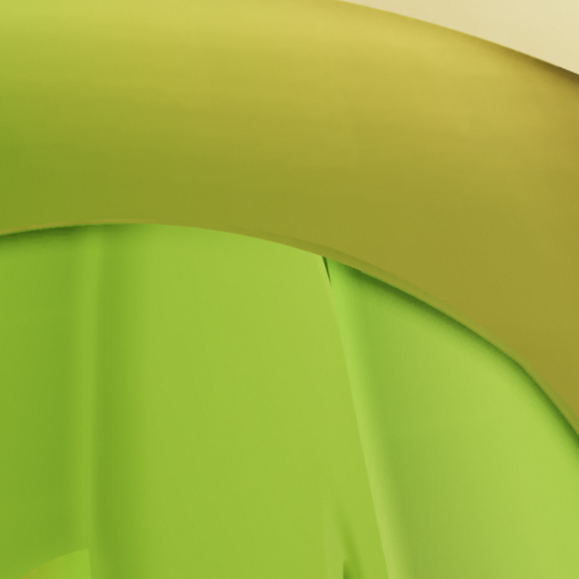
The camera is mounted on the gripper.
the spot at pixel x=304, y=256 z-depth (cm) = 6.2
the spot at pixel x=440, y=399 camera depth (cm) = 2.0
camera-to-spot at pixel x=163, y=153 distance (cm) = 1.9
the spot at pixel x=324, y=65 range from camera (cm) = 2.2
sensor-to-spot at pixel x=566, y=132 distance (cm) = 2.1
